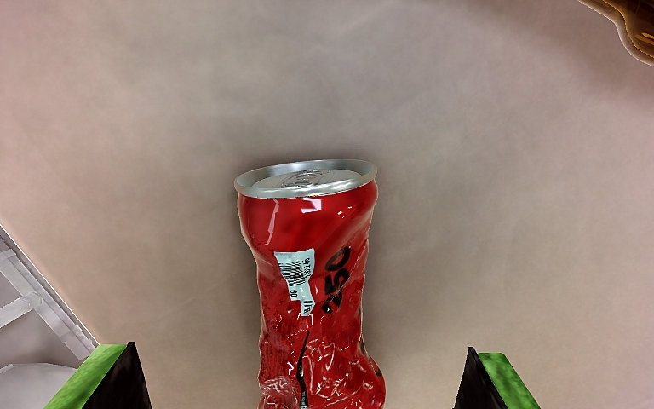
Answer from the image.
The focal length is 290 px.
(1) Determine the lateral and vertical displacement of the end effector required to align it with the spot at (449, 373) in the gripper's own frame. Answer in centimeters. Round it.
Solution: right by 7, then down by 8
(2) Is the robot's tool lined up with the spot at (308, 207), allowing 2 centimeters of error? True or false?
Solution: false
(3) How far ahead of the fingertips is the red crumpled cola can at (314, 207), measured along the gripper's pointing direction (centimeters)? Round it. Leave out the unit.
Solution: 2
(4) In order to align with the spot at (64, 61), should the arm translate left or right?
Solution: left
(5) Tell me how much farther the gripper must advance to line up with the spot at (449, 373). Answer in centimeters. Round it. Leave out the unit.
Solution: 6
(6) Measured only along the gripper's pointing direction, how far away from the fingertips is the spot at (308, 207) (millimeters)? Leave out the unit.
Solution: 20
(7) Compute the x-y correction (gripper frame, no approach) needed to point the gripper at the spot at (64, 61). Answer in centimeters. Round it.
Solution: left by 11, then up by 8
